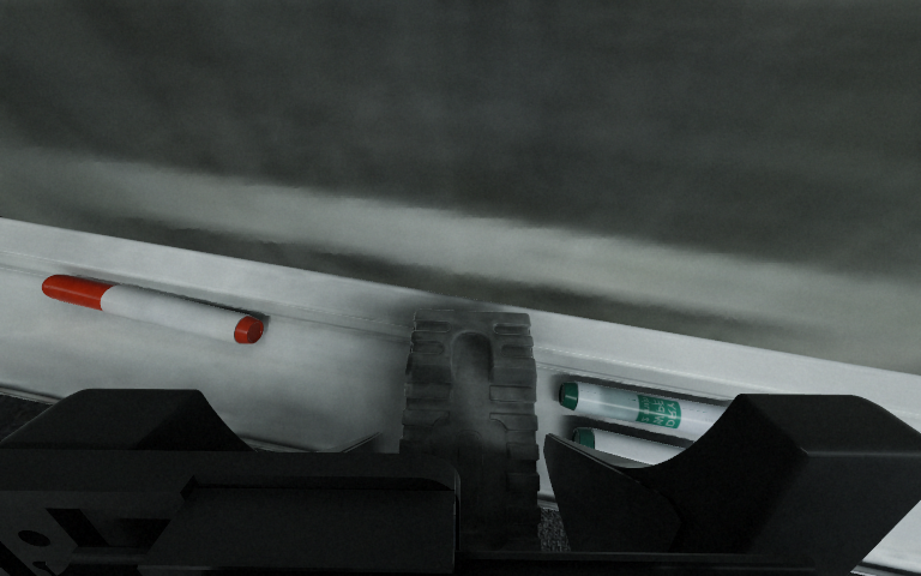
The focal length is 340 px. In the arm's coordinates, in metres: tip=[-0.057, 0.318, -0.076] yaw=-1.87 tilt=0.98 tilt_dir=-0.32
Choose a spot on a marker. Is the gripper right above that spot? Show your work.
Marker: at (214, 328)
Going straight down, the gripper lands at: (463, 442)
Error right in the image ~ -0.145 m
Error up in the image ~ 0.060 m
Image right, in the arm's axes = (cos(yaw), sin(yaw)) = (cos(-1.87), sin(-1.87)) = (-0.295, -0.956)
Image up, in the arm's axes = (-sin(yaw), cos(yaw)) = (0.956, -0.295)
Move = error right * image right + error up * image up = -0.145 * (-0.295, -0.956) + 0.060 * (0.956, -0.295) = (0.100, 0.121) m
Goal = tip + move = (-0.057, 0.318) + (0.100, 0.121) = (0.043, 0.439) m
Length of the move = sqrt(0.100**2 + 0.121**2) = 0.157 m
Lined up (within 0.02 m)? 0.157 >= 0.02, so no
